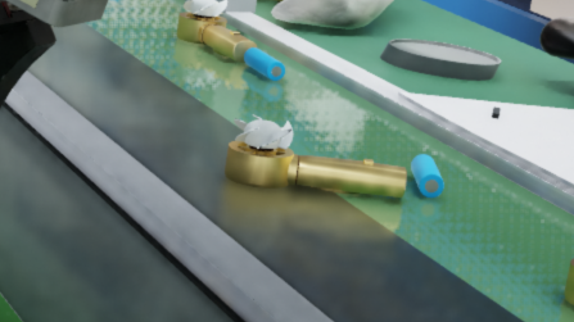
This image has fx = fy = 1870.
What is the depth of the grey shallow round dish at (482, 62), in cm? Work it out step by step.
True size ≈ 11.1 cm
Edge pixels: (383, 49), (497, 68)
Apparent size = √((497 - 383)² + (68 - 49)²) = 116 px
Depth = focal length × true size / apparent size = 1870 × 11.1 / 116 = 178.9 cm
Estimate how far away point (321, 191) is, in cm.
132.4
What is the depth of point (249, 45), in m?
1.741
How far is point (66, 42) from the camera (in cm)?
174.1
